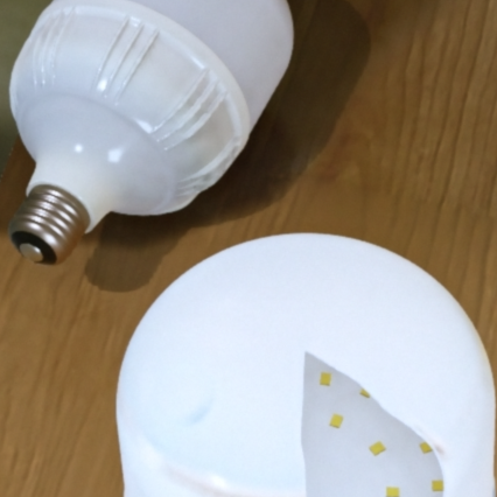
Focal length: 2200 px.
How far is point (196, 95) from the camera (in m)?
0.838
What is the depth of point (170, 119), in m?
0.833
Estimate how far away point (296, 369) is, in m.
0.520
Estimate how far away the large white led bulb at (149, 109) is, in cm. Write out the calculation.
Real size ≈ 9.5 cm
Endpoints: (25, 41), (236, 157)
Size in pixels = √((236 - 25)² + (157 - 41)²) = 241 px
Distance = focal length × real size / size in pixels = 2200 × 9.5 / 241 = 86.7 cm
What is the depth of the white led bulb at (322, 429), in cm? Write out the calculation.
Real size ≈ 9.0 cm
Endpoints: (117, 429), (494, 429)
Size in pixels = 494 - 117 = 377 px
Distance = focal length × real size / size in pixels = 2200 × 9.0 / 377 = 52.5 cm
